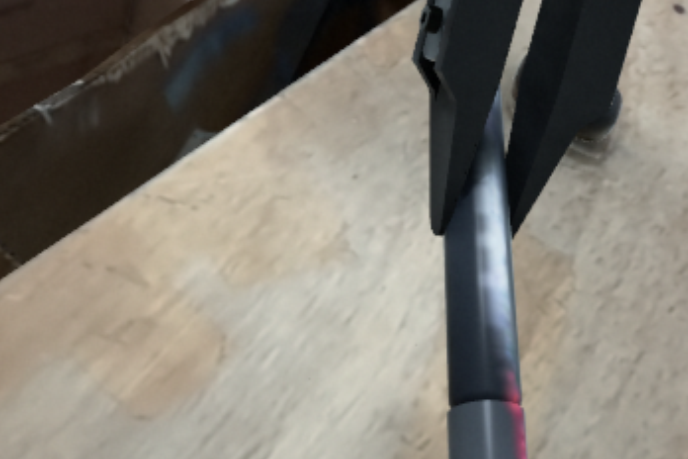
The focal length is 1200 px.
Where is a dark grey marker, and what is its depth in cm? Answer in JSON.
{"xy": [483, 297], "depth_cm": 23.9}
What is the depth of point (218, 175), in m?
0.465
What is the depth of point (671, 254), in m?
0.535
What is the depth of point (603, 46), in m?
0.242
